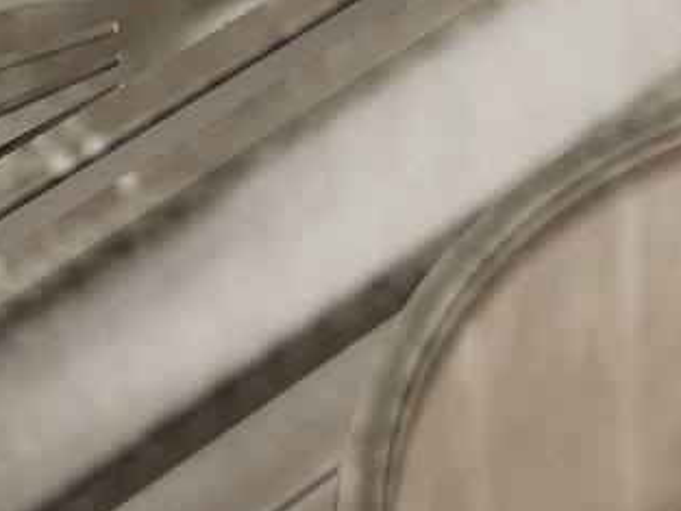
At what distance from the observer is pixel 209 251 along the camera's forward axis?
18.35 inches

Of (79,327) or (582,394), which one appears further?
(79,327)

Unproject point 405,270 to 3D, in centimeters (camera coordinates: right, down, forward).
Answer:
(1.3, 0.3, 49.5)

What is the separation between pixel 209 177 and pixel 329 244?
0.105 ft

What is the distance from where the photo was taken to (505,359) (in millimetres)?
373

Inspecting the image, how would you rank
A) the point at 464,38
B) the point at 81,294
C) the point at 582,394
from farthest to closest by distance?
the point at 464,38, the point at 81,294, the point at 582,394

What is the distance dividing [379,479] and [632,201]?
71 mm

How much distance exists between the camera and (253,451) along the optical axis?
18.45 inches

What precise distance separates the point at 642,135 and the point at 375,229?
0.408 feet

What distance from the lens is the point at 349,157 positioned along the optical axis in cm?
48.0

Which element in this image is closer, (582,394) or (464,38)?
(582,394)

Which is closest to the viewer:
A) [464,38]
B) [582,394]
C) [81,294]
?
[582,394]

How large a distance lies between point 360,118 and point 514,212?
0.12 meters

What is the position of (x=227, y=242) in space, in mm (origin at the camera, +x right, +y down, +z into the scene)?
(-21, -2, 468)

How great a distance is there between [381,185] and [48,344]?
76mm

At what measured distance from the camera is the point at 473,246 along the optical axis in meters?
0.36

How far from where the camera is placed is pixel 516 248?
1.184 ft

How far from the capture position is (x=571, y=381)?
0.39 meters

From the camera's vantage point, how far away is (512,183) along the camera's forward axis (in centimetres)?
50.7

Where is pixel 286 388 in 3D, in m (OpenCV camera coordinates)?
(-0.010, 0.025, 0.479)

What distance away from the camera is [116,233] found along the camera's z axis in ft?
1.49

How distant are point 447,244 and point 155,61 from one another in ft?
0.24
